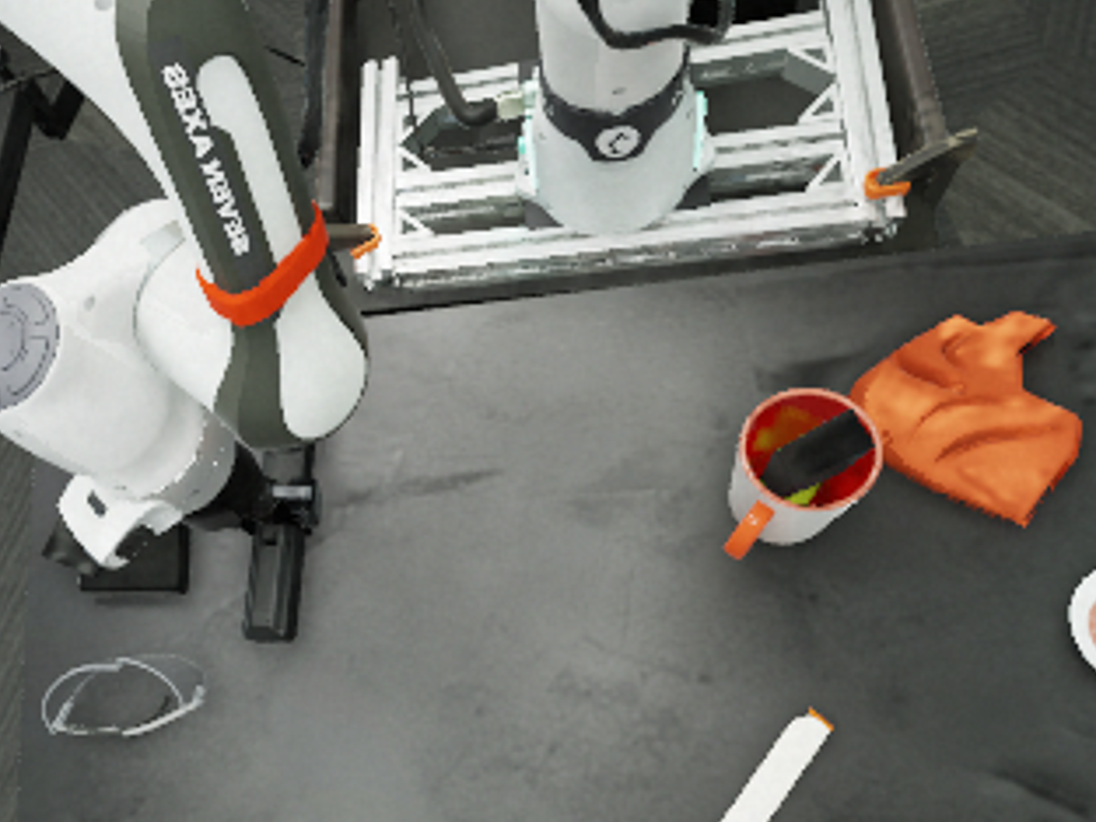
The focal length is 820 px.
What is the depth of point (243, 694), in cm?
72.3
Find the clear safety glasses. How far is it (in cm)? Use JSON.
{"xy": [57, 697], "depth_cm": 73.4}
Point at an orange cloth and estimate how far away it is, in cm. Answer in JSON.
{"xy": [992, 431], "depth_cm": 63.9}
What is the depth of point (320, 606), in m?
0.732
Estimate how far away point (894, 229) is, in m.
0.739
